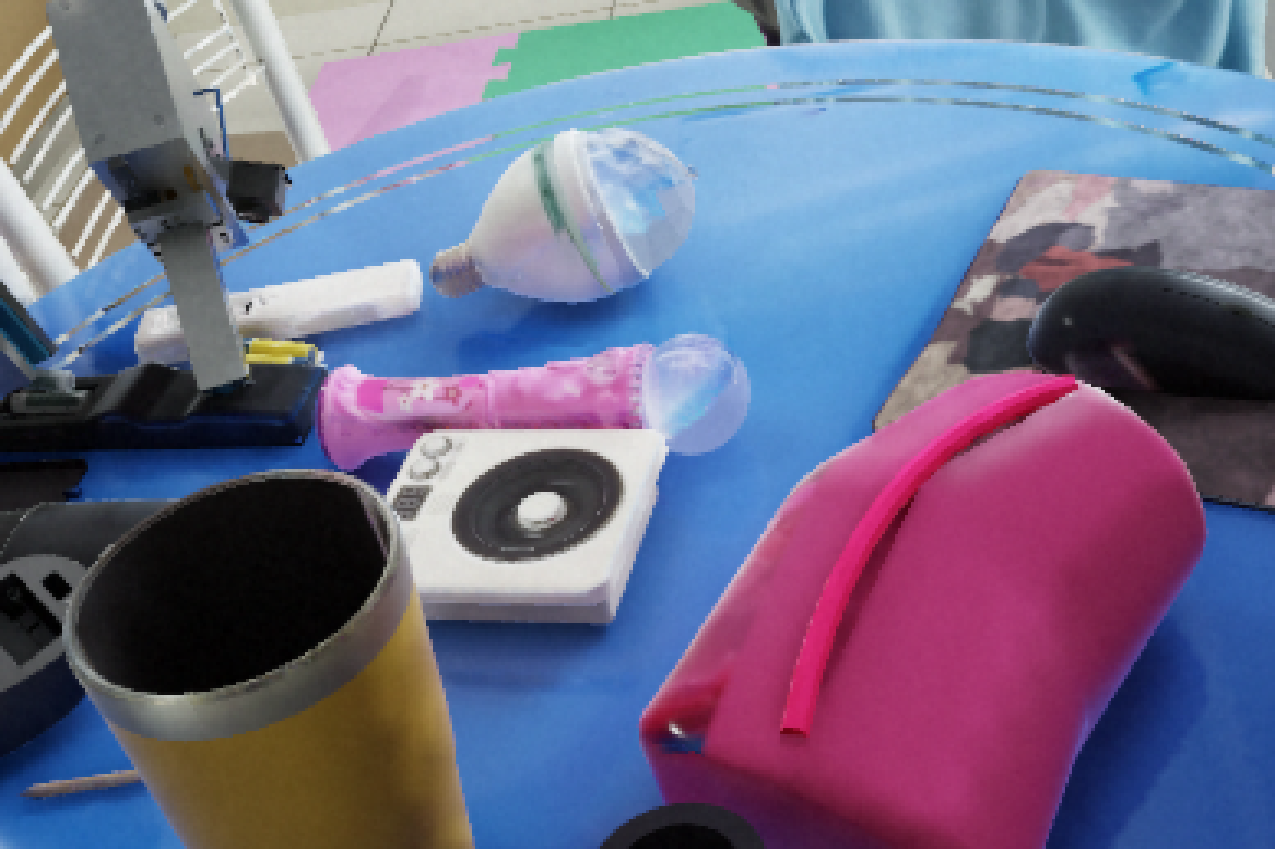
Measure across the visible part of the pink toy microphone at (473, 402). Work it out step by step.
Physical size ≈ 19.0 cm
Endpoints: (315, 409), (750, 392)
Size in the image = √((750 − 315)² + (409 − 392)²) = 435 px
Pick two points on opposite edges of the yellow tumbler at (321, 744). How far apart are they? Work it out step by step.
Physical size ≈ 8.2 cm
Endpoints: (177, 836), (438, 671)
Size in the image = √((438 − 177)² + (836 − 671)²) = 309 px
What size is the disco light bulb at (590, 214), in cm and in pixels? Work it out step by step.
Physical size ≈ 10.2 cm
Endpoints: (481, 214), (694, 214)
Size in the image = 694 − 481 = 213 px
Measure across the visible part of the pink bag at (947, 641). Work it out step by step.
Physical size ≈ 12.0 cm
Endpoints: (754, 545), (1098, 717)
Size in the image = √((1098 − 754)² + (717 − 545)²) = 385 px
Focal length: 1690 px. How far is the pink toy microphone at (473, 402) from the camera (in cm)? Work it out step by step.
Distance from the camera = focal length × physical size / size in the image = 1690 × 19.0 / 435 = 73.8 cm
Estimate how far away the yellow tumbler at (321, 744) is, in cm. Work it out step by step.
Distance from the camera = focal length × physical size / size in the image = 1690 × 8.2 / 309 = 44.8 cm
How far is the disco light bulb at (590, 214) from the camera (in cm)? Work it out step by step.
Distance from the camera = focal length × physical size / size in the image = 1690 × 10.2 / 213 = 80.9 cm
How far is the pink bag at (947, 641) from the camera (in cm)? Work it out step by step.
Distance from the camera = focal length × physical size / size in the image = 1690 × 12.0 / 385 = 52.7 cm
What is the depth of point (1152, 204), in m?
0.810
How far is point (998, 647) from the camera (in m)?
0.496
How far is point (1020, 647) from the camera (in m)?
0.502
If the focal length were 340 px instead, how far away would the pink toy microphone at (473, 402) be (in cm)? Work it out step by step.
Distance from the camera = focal length × physical size / size in the image = 340 × 19.0 / 435 = 14.9 cm
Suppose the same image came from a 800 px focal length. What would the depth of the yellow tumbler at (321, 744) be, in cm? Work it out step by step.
Distance from the camera = focal length × physical size / size in the image = 800 × 8.2 / 309 = 21.2 cm
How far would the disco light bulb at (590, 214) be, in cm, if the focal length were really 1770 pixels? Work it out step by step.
Distance from the camera = focal length × physical size / size in the image = 1770 × 10.2 / 213 = 84.8 cm
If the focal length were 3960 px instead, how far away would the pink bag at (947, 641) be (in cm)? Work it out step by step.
Distance from the camera = focal length × physical size / size in the image = 3960 × 12.0 / 385 = 123.4 cm
